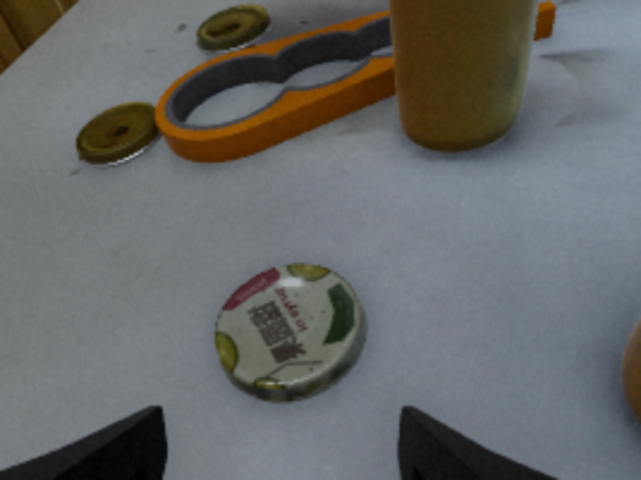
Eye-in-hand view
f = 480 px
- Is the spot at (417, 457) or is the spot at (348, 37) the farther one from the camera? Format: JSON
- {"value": "spot at (348, 37)"}
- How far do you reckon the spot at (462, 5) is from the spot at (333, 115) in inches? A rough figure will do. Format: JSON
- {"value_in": 4}
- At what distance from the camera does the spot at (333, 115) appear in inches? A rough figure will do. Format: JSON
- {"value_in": 11}
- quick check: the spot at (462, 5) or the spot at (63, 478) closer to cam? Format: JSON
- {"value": "spot at (63, 478)"}
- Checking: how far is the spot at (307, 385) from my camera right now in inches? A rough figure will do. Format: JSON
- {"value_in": 6}
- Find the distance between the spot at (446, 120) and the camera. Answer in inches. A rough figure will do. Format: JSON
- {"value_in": 9}
